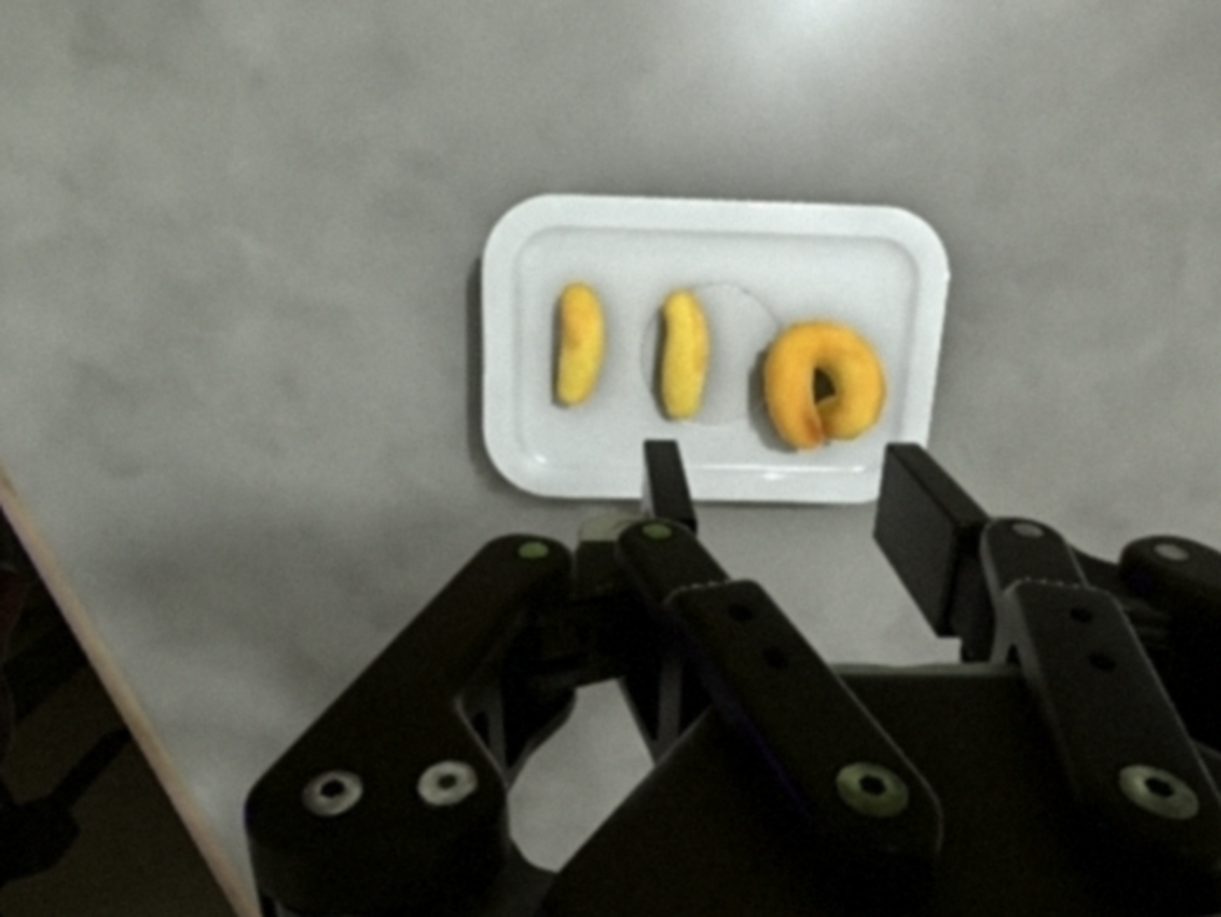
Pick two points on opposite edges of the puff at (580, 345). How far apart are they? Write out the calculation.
Real size ~ 4.1 cm
Edges: (578, 404), (584, 283)
Size in the image = sqrt((584 - 578)**2 + (404 - 283)**2) = 121 px
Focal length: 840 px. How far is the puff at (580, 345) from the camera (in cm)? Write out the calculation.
Distance from the camera = focal length * real size / size in the image = 840 * 4.1 / 121 = 28.5 cm
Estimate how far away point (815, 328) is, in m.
0.276
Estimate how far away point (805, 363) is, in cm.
27.4
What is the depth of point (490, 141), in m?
0.302
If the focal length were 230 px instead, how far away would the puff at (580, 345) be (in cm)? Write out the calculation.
Distance from the camera = focal length * real size / size in the image = 230 * 4.1 / 121 = 7.8 cm
